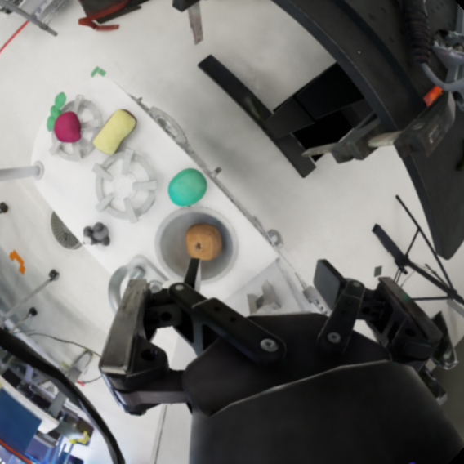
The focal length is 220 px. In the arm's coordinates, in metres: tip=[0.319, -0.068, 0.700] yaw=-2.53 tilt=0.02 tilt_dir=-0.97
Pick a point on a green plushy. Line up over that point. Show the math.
Green plushy: at (181, 191)
Spot straight below the gripper: (228, 183)
Error right in the picture ≈ -0.090 m
Error up in the picture ≈ 0.030 m (measured in the arm's xy plane; from this camera angle, the point appears below the landing spot)
Picture right, in the arm's axes = (cos(yaw), sin(yaw)) = (cos(-2.53), sin(-2.53)) = (-0.819, -0.574)
Picture up, in the arm's axes = (-sin(yaw), cos(yaw)) = (0.574, -0.819)
Move = error right × picture right + error up × picture up = -0.090 × (-0.819, -0.574) + 0.030 × (0.574, -0.819) = (0.091, 0.027) m
Goal = tip + move = (0.319, -0.068) + (0.091, 0.027) = (0.410, -0.041) m
Length of the move = √(0.091² + 0.027²) = 0.095 m
Lined up before moving (within 0.02 m)? 0.095 ≥ 0.02, so no
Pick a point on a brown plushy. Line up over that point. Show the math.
Brown plushy: at (199, 246)
Spot straight below the gripper: (228, 183)
Error right in the picture ≈ -0.068 m
Error up in the picture ≈ -0.084 m
Picture right, in the arm's axes = (cos(yaw), sin(yaw)) = (cos(-2.53), sin(-2.53)) = (-0.819, -0.574)
Picture up, in the arm's axes = (-sin(yaw), cos(yaw)) = (0.574, -0.819)
Move = error right × picture right + error up × picture up = -0.068 × (-0.819, -0.574) + (-0.084) × (0.574, -0.819) = (0.007, 0.108) m
Goal = tip + move = (0.319, -0.068) + (0.007, 0.108) = (0.326, 0.040) m
Length of the move = √(0.007² + 0.108²) = 0.108 m
Lined up before moving (within 0.02 m)? 0.108 ≥ 0.02, so no
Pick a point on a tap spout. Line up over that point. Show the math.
Tap spout: at (114, 300)
Spot straight below the gripper: (228, 183)
Error right in the picture ≈ -0.180 m
Error up in the picture ≈ -0.112 m
Picture right, in the arm's axes = (cos(yaw), sin(yaw)) = (cos(-2.53), sin(-2.53)) = (-0.819, -0.574)
Picture up, in the arm's axes = (-sin(yaw), cos(yaw)) = (0.574, -0.819)
Move = error right × picture right + error up × picture up = -0.180 × (-0.819, -0.574) + (-0.112) × (0.574, -0.819) = (0.083, 0.195) m
Goal = tip + move = (0.319, -0.068) + (0.083, 0.195) = (0.402, 0.127) m
Length of the move = √(0.083² + 0.195²) = 0.212 m
Lined up before moving (within 0.02 m)? 0.212 ≥ 0.02, so no
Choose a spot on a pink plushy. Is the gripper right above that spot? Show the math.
Pink plushy: at (69, 123)
Spot straight below the gripper: (228, 183)
Error right in the picture ≈ -0.303 m
Error up in the picture ≈ 0.160 m
Picture right, in the arm's axes = (cos(yaw), sin(yaw)) = (cos(-2.53), sin(-2.53)) = (-0.819, -0.574)
Picture up, in the arm's axes = (-sin(yaw), cos(yaw)) = (0.574, -0.819)
Move = error right × picture right + error up × picture up = -0.303 × (-0.819, -0.574) + 0.160 × (0.574, -0.819) = (0.340, 0.043) m
Goal = tip + move = (0.319, -0.068) + (0.340, 0.043) = (0.659, -0.025) m
Length of the move = √(0.340² + 0.043²) = 0.343 m
Lined up (within 0.02 m)? 0.343 ≥ 0.02, so no
